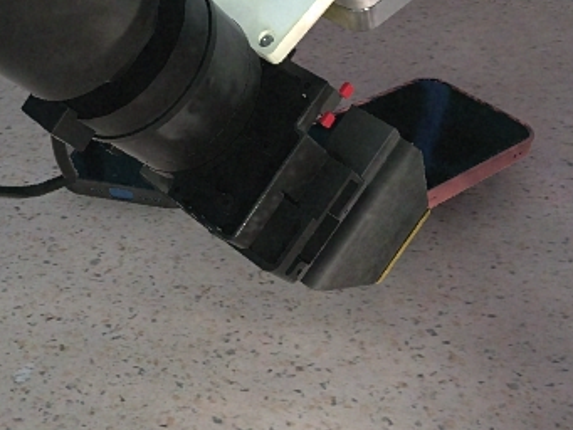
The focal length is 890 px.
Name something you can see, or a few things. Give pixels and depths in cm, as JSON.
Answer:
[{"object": "black phone case", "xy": [91, 187], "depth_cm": 43.7}, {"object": "red phone case", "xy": [457, 187], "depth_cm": 39.6}]

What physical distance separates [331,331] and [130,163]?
14.7 cm

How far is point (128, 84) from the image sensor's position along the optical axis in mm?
256

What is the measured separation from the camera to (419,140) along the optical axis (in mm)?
417

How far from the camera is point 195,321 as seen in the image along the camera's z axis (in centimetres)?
37.3

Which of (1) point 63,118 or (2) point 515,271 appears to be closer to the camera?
(1) point 63,118

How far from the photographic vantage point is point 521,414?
33.5 cm

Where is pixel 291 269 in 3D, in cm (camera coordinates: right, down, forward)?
(0.2, 1.8, 29.2)

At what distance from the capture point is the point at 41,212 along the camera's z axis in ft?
1.42

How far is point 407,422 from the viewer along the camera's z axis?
1.087 feet

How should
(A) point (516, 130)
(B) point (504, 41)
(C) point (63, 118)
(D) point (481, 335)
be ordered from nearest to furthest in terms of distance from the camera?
(C) point (63, 118) < (D) point (481, 335) < (A) point (516, 130) < (B) point (504, 41)

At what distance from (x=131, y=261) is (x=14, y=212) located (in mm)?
73

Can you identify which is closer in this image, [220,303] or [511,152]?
[220,303]

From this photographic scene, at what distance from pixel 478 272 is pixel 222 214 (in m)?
0.16

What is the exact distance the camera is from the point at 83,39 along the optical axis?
9.03 inches

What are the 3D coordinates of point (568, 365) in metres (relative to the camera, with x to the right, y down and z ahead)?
(0.113, 0.060, 0.355)

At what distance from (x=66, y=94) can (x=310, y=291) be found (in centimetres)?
17.3

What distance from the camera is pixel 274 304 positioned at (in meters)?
0.38
